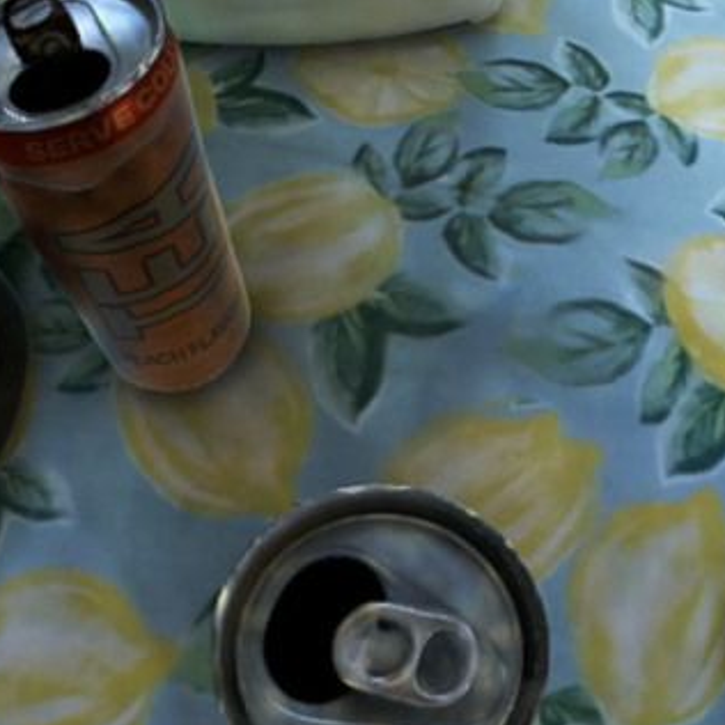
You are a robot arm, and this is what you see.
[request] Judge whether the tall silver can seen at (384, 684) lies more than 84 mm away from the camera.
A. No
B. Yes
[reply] B
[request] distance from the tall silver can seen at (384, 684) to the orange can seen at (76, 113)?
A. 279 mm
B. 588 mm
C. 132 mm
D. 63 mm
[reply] C
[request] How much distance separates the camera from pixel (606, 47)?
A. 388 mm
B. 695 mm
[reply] A
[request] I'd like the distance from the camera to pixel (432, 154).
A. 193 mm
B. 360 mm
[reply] B
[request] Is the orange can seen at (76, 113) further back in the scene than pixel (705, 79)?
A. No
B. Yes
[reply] A
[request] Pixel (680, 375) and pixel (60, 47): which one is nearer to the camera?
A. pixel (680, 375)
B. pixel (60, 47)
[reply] B
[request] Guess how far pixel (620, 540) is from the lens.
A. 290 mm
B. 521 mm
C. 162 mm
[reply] A
